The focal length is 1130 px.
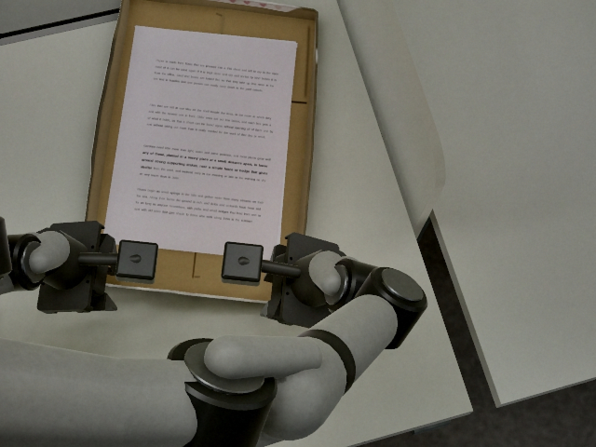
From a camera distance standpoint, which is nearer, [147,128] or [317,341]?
[317,341]

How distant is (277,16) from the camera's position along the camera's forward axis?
148.9cm

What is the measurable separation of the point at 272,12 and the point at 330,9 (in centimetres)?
8.0

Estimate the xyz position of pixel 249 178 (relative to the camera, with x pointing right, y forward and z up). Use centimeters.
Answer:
(-6.1, 140.7, 5.6)

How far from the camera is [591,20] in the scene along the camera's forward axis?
5.027ft

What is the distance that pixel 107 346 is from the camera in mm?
1335

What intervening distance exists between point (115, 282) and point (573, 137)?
0.615 metres

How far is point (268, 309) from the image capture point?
1.249m

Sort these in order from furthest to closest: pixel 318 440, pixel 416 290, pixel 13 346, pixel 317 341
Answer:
pixel 318 440, pixel 416 290, pixel 317 341, pixel 13 346

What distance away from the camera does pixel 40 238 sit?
46.25 inches

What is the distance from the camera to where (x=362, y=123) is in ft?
4.777

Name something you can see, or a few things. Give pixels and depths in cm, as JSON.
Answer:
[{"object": "white paper", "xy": [167, 186], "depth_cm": 139.6}, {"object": "cardboard box lid", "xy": [169, 13], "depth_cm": 147.8}]

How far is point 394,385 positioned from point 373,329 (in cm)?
34.9

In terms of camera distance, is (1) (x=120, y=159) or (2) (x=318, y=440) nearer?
(2) (x=318, y=440)

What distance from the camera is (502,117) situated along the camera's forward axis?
147.3 centimetres

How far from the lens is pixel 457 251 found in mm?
1407

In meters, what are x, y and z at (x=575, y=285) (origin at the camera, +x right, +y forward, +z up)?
(0.344, 1.404, -0.077)

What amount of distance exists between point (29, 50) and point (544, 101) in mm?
671
